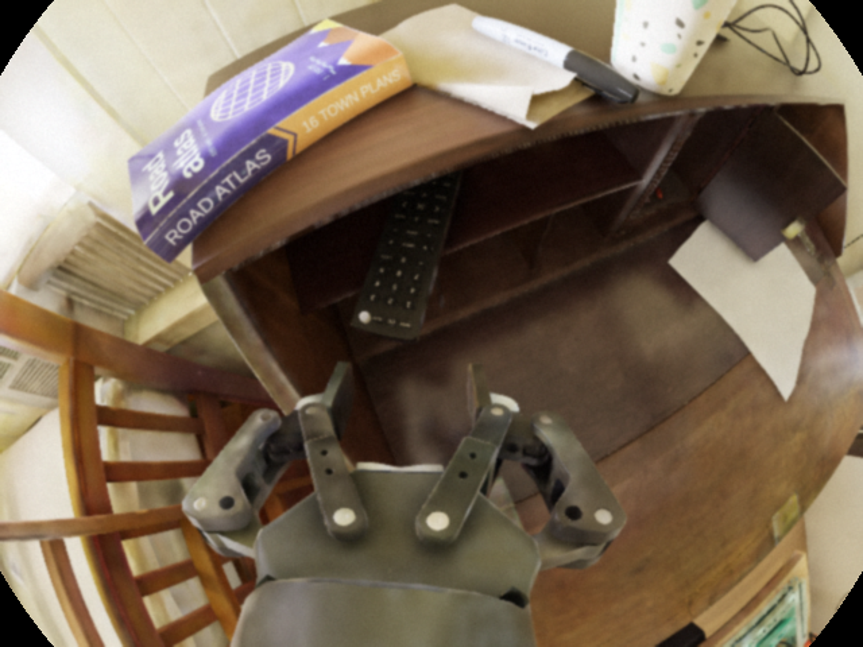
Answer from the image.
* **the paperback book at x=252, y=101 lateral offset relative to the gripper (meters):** left by 0.098
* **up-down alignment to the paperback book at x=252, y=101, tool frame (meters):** up by 0.156
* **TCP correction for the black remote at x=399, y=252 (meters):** left by 0.013 / up by 0.042
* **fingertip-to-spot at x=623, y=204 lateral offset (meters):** right by 0.232
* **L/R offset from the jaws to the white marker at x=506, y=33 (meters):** right by 0.064
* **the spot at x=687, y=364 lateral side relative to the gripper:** right
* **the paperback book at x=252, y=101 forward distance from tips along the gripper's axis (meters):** 0.049
